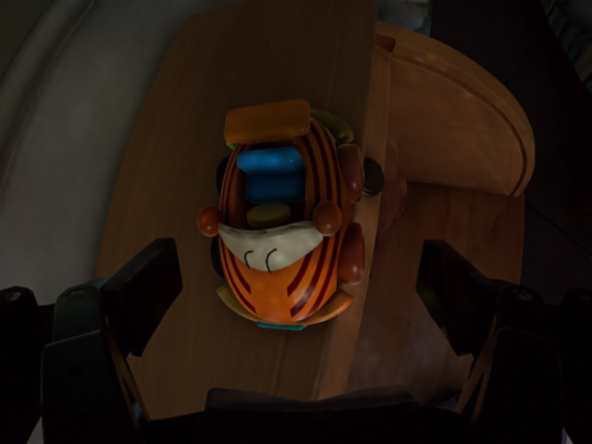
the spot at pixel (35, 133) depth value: 0.185 m
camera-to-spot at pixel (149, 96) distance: 0.256 m
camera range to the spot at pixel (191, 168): 0.212 m
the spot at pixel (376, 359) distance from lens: 0.518 m
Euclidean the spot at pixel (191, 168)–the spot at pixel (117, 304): 0.172 m
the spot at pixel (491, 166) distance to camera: 0.408 m
